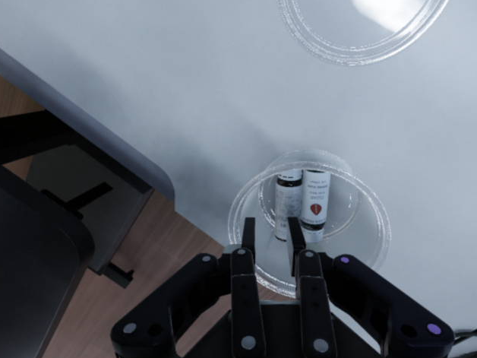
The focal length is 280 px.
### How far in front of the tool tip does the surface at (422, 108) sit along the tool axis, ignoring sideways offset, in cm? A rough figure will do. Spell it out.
six centimetres

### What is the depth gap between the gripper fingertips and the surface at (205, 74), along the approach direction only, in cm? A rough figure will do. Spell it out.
nine centimetres

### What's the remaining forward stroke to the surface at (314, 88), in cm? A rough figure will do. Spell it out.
seven centimetres

